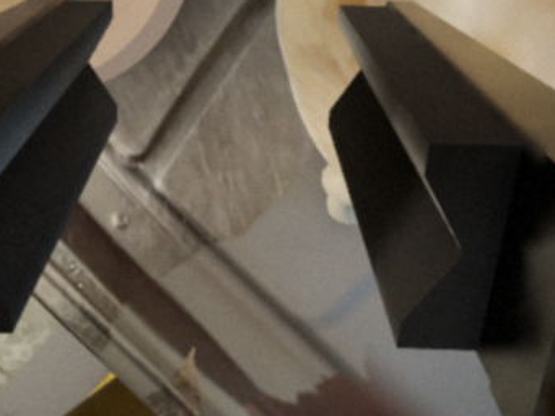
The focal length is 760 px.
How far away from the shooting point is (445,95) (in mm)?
77

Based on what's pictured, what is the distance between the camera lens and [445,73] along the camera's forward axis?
0.09 m

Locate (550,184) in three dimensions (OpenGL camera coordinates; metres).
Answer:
(0.020, 0.002, -0.058)

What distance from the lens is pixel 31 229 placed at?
79 millimetres

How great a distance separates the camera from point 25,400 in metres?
1.31

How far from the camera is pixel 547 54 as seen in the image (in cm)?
21.0

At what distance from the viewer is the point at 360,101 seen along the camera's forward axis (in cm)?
11.9

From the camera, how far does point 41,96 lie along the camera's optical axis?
79 millimetres

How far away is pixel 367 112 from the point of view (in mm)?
113

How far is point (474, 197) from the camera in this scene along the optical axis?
0.214ft
